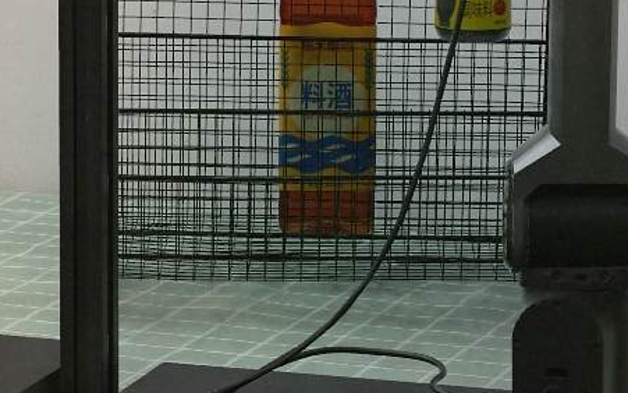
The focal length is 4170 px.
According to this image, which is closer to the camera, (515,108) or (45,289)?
(45,289)

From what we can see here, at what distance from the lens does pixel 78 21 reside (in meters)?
2.686

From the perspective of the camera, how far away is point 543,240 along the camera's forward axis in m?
2.629

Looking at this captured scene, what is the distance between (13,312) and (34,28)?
0.469 metres

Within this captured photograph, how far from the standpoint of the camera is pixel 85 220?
106.70 inches

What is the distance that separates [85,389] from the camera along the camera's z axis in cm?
273.3

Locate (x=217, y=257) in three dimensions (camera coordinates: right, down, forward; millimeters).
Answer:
(-70, 44, 3047)

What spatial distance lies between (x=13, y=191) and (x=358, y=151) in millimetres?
480

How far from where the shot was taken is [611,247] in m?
2.632

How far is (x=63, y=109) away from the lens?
106.11 inches

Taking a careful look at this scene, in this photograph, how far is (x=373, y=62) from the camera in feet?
10.237

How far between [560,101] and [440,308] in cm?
50.3

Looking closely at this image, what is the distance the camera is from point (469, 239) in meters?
3.115

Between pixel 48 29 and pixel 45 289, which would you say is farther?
pixel 48 29

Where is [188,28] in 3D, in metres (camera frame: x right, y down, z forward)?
(-0.103, -0.138, 3.429)

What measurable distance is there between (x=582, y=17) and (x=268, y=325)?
52.7 centimetres

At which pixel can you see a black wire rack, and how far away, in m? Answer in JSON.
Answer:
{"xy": [213, 257], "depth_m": 3.047}
